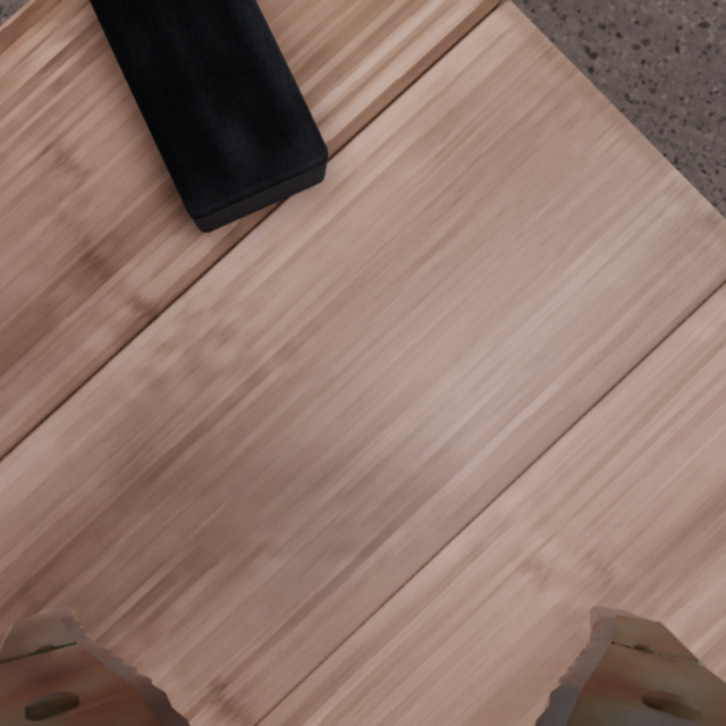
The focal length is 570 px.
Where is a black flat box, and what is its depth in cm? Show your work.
Position in the image: (196, 51)
Edges: (144, 120), (282, 55)
Span in pixels = √((282 − 144)² + (120 − 55)²) = 153 px
Physical span ≈ 6.0 cm
Depth = focal length × physical span ÷ span in pixels = 570 × 6.0 ÷ 153 = 22.4 cm
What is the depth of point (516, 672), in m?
0.24
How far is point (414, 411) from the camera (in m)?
0.24
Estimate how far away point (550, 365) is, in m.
0.25
